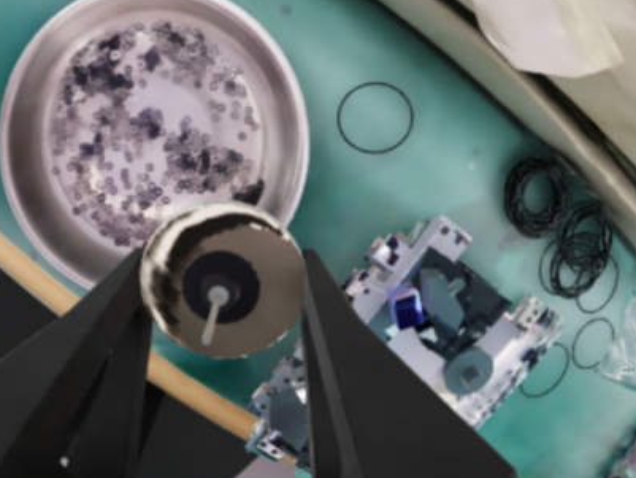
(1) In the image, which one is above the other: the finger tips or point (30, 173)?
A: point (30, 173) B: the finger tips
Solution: A: point (30, 173)
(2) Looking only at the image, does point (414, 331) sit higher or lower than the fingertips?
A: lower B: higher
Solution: A: lower
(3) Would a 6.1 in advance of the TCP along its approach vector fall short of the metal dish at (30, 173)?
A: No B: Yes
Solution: A: No
